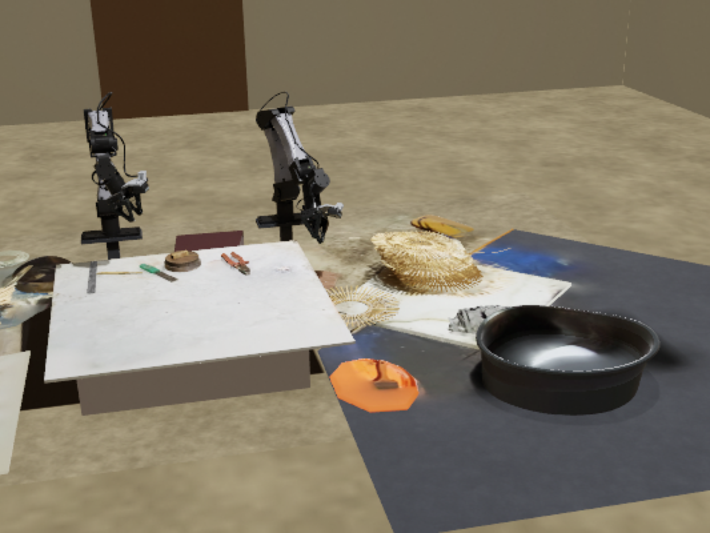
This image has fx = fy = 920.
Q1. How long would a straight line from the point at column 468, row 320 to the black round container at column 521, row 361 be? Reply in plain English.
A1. roughly 0.25 meters

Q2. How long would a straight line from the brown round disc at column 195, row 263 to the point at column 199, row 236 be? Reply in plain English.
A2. roughly 0.60 meters

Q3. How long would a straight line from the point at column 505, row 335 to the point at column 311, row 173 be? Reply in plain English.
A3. roughly 0.87 meters

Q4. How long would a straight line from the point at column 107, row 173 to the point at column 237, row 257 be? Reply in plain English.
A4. roughly 0.50 meters

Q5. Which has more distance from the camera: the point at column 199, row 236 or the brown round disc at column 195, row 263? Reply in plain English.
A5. The point at column 199, row 236, I'd say.

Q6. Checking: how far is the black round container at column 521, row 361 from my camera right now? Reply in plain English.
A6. About 2.63 meters from the camera.

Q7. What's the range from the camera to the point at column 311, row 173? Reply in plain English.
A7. Estimated at 3.11 meters.

